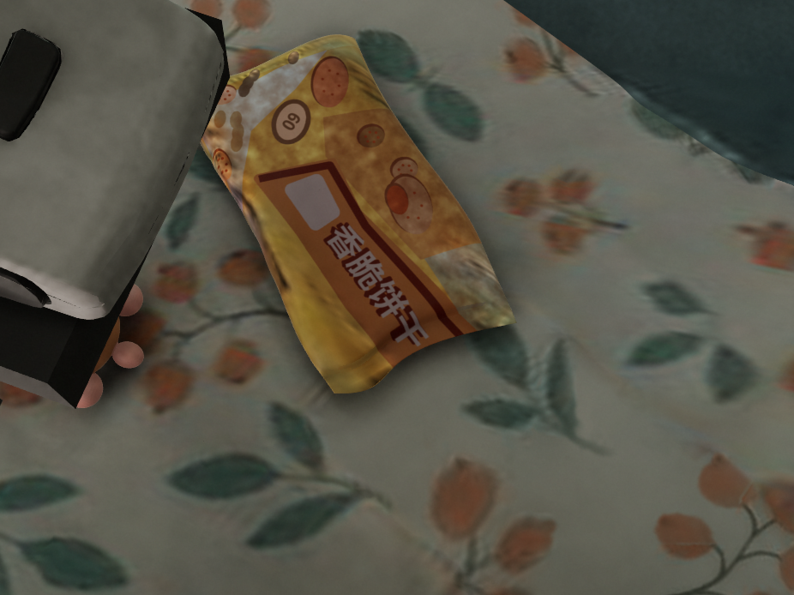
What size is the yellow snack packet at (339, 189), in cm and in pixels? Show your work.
Actual size ≈ 15.1 cm
Edge pixels: (273, 58), (420, 349)
Size in pixels = √((420 - 273)² + (349 - 58)²) = 326 px
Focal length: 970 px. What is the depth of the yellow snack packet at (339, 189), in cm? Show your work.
Depth = focal length · actual size / size in pixels = 970 · 15.1 / 326 = 44.9 cm
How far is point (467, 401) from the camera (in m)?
0.41
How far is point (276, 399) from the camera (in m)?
0.41
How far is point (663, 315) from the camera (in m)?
0.43
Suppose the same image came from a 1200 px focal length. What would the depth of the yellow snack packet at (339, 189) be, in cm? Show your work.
Depth = focal length · actual size / size in pixels = 1200 · 15.1 / 326 = 55.6 cm
